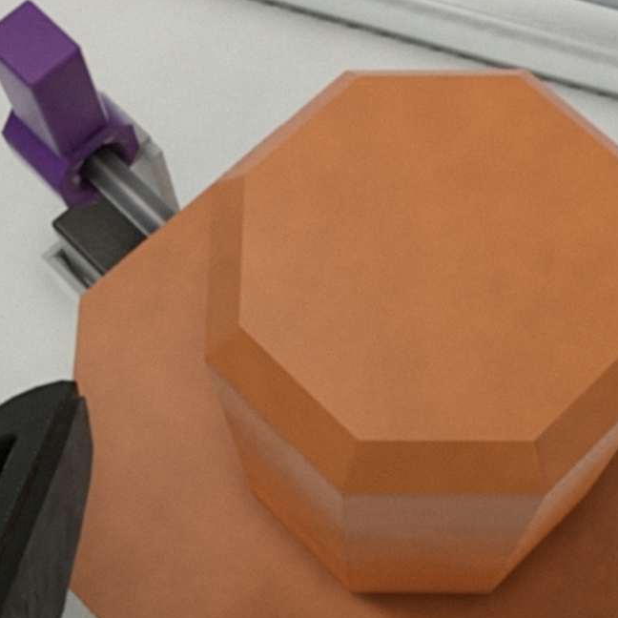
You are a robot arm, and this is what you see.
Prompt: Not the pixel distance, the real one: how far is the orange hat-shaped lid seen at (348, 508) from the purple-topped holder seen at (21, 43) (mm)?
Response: approx. 107 mm

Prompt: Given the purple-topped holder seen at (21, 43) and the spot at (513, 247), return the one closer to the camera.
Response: the spot at (513, 247)

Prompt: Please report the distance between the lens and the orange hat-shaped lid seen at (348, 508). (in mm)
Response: approx. 123 mm

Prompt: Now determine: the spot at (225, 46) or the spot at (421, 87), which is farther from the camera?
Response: the spot at (225, 46)

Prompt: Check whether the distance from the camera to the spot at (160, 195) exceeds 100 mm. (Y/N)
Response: Y

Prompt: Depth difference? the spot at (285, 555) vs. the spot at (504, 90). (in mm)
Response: approx. 44 mm

